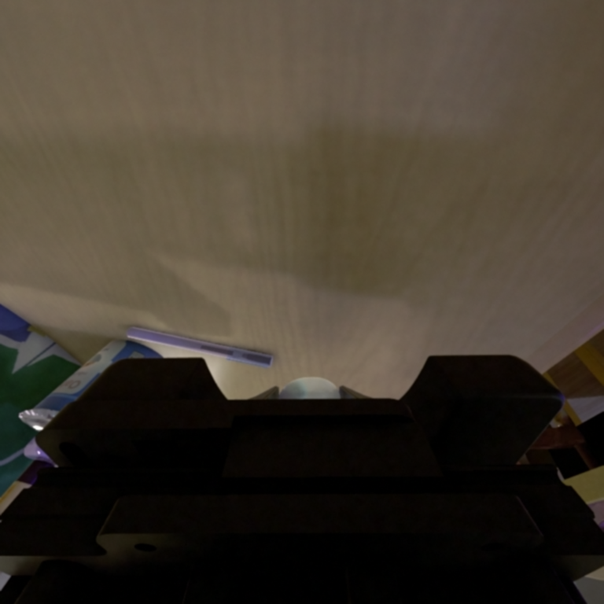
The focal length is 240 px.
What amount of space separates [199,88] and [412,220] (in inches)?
4.65

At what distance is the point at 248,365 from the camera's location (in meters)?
0.245

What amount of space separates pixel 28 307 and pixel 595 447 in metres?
0.682

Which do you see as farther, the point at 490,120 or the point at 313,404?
the point at 490,120

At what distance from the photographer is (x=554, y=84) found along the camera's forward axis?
8.9 centimetres

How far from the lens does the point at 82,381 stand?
0.687 feet

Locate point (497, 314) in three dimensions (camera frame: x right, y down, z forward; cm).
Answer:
(12.9, 0.9, 15.8)

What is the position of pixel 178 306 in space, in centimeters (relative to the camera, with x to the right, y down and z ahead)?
(-10.5, 0.4, 20.3)

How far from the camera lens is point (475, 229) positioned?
0.126 metres

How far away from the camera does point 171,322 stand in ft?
0.719

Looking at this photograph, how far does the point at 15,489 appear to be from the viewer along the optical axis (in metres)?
0.178

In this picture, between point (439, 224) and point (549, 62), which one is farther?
point (439, 224)

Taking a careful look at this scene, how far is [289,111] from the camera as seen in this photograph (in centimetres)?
10.6

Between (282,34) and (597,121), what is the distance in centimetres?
12.6

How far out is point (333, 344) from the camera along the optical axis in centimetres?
20.4

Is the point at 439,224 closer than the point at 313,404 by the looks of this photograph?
No

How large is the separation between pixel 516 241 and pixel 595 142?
44mm
